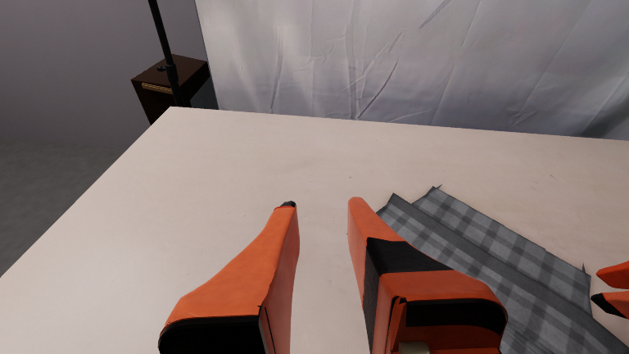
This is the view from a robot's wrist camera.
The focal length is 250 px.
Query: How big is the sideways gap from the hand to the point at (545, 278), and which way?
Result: right by 33.3 centimeters
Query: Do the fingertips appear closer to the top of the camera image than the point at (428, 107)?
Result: no
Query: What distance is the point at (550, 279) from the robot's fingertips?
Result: about 43.5 centimeters
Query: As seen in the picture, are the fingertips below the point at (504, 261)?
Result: no
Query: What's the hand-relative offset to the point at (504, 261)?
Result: right by 28.7 centimeters, then down by 21.8 centimeters, then forward by 17.3 centimeters
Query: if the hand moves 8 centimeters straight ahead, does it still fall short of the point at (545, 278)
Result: yes
